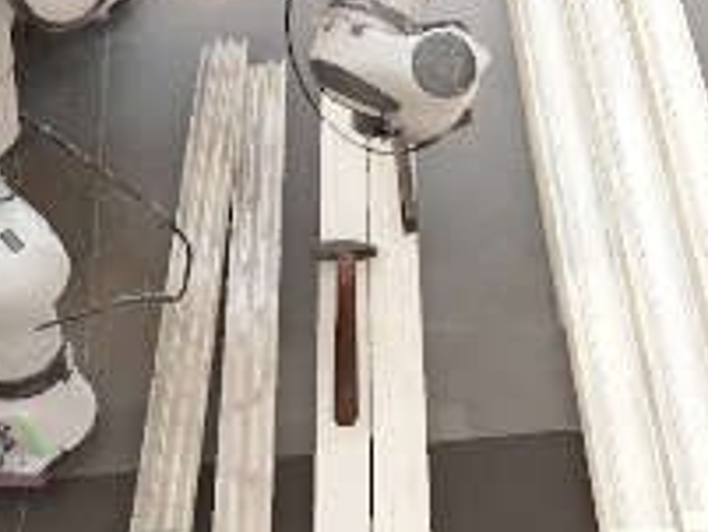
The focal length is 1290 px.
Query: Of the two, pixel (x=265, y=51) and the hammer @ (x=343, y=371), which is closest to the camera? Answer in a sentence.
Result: When pixel (x=265, y=51) and the hammer @ (x=343, y=371) are compared by distance to the camera, the closer is the hammer @ (x=343, y=371).
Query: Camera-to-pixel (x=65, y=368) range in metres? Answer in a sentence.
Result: The distance from the camera to pixel (x=65, y=368) is 1.49 meters.
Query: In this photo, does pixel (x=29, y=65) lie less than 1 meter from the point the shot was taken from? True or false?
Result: false
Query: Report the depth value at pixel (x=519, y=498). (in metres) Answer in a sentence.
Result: Looking through the camera, pixel (x=519, y=498) is about 1.53 meters away.
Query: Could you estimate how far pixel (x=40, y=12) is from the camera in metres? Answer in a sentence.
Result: From the lens, pixel (x=40, y=12) is about 1.11 meters away.
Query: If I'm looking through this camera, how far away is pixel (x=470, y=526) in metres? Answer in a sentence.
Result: The estimated depth of pixel (x=470, y=526) from the camera is 1.50 meters.
